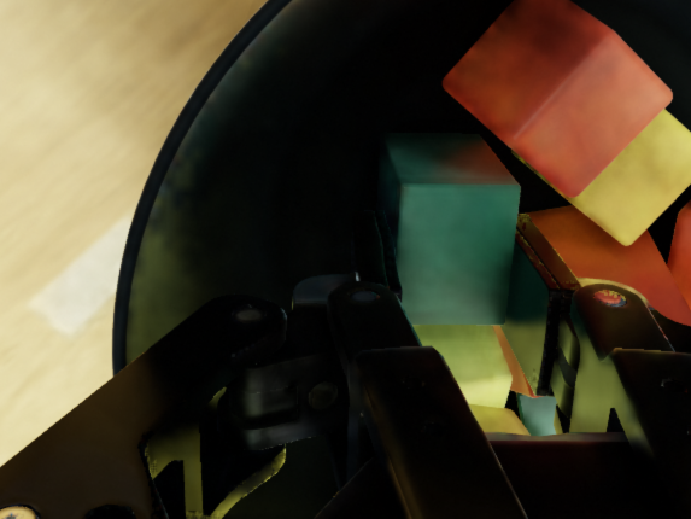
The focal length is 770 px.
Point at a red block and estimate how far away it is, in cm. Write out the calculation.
Pixel: (566, 83)
Opposite edges: (490, 26), (625, 147)
Span in pixels = sqrt((625 - 490)^2 + (147 - 26)^2) = 181 px
Actual span: about 3.5 cm
Depth = focal length * actual span / span in pixels = 770 * 3.5 / 181 = 14.9 cm
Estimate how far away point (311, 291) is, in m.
0.135
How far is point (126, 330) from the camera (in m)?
0.122
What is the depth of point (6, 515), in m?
0.078
